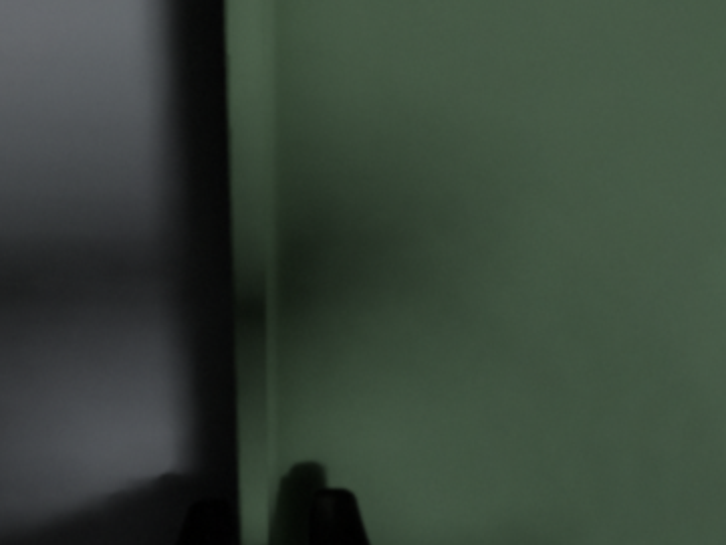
More than 20 centimeters between the camera and pixel [315, 493]?
1. No 2. Yes
1.
What's the additional depth of pixel [696, 182] compared with pixel [335, 138]?
1. 2.2 centimeters 2. 3.6 centimeters
1.
How far is pixel [186, 396] from where the picture was taken?
1. 13.3 centimeters 2. 18.6 centimeters
1.
From where the camera sits, does pixel [380, 235] lie nearer than pixel [569, 487]?
1. Yes 2. No
1.
What's the distance from my viewpoint to pixel [386, 408]?
1. 9.4 centimeters 2. 13.9 centimeters 3. 6.4 centimeters
2.
